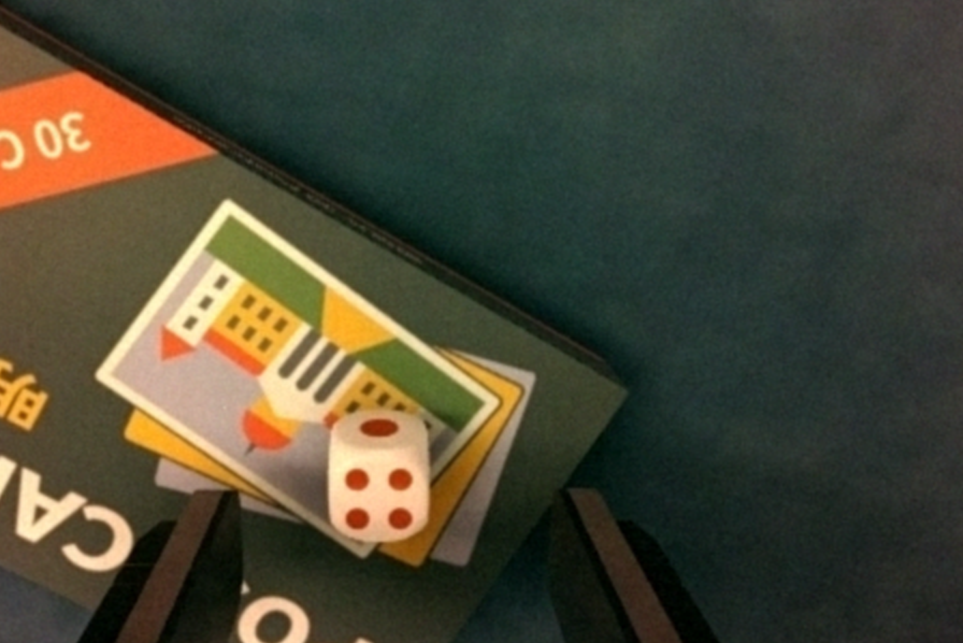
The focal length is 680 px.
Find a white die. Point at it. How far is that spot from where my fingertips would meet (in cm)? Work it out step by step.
Where the fingertips would meet: at (395, 547), depth ≈ 11.6 cm
White die: at (381, 476), depth ≈ 11.1 cm
Ahead = object depth - fingertip depth = 11.1 - 11.6 = -0.5 cm
Right of the fingertips ≈ -0.2 cm
Down from the fingertips ≈ -1.4 cm
Total distance = sqrt(ahead^2 + right^2 + down^2) = sqrt((-0.5)^2 + (-0.2)^2 + (-1.4)^2) = 1.5 cm
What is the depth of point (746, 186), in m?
0.137
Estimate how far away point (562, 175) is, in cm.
13.6
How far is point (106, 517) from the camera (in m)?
0.132
